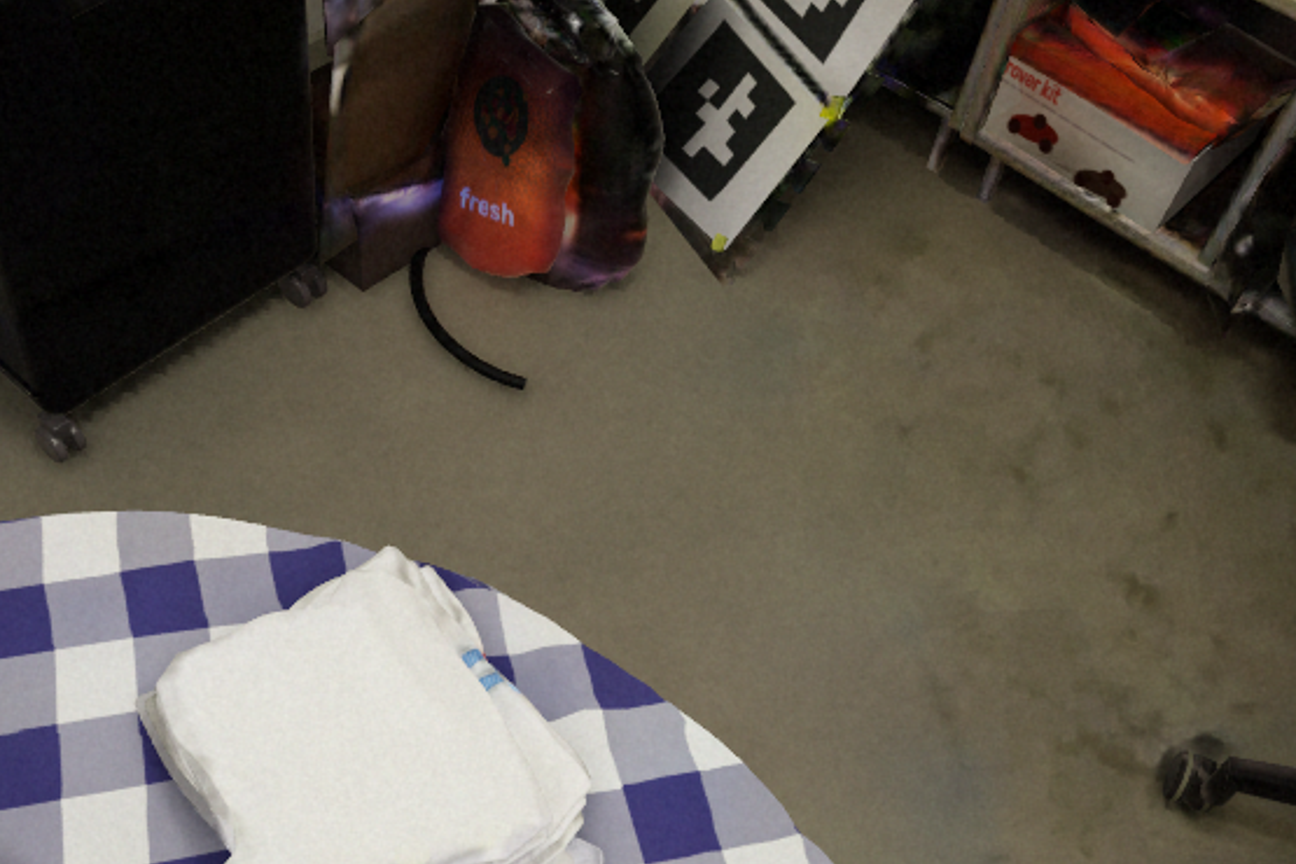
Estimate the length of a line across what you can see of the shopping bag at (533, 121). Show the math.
Physical size: about 25.3 cm
Edges: (450, 106), (662, 145)
Size in pixels = sqrt((662 - 450)^2 + (145 - 106)^2) = 216 px
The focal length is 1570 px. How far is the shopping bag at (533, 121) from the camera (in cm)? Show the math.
Distance = focal length * physical size / size in pixels = 1570 * 25.3 / 216 = 183.9 cm
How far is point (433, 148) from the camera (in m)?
1.921
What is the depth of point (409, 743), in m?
0.774
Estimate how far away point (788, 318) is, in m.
2.009
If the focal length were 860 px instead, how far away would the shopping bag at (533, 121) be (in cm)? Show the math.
Distance = focal length * physical size / size in pixels = 860 * 25.3 / 216 = 100.7 cm
